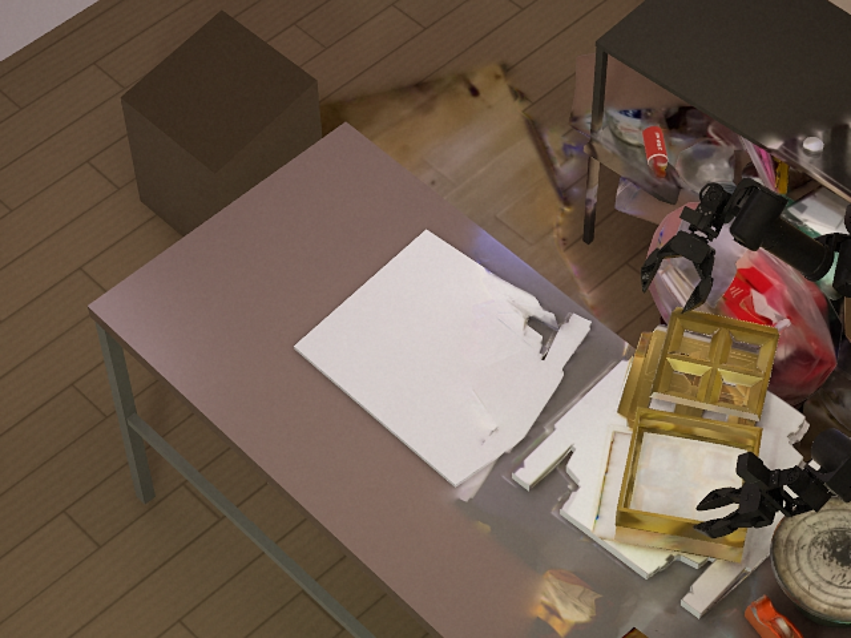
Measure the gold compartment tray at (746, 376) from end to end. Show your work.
Actual span ≈ 24.1 cm
Edge pixels: (661, 351), (770, 375)
Span in pixels = sqrt((770 - 661)^2 + (375 - 351)^2) = 112 px
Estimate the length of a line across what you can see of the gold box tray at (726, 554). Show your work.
Actual span ≈ 25.8 cm
Edge pixels: (615, 534), (743, 552)
Span in pixels = sqrt((743 - 615)^2 + (552 - 534)^2) = 129 px
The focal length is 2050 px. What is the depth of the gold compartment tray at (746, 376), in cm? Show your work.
Distance from the camera = focal length * actual span / span in pixels = 2050 * 24.1 / 112 = 441.1 cm
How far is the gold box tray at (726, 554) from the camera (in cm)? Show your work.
Distance from the camera = focal length * actual span / span in pixels = 2050 * 25.8 / 129 = 410.0 cm
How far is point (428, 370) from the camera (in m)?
4.475
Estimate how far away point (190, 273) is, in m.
4.665
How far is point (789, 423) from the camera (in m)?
4.363
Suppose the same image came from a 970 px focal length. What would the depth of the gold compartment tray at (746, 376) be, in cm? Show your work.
Distance from the camera = focal length * actual span / span in pixels = 970 * 24.1 / 112 = 208.7 cm
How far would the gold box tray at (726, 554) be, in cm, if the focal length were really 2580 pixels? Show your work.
Distance from the camera = focal length * actual span / span in pixels = 2580 * 25.8 / 129 = 516.0 cm
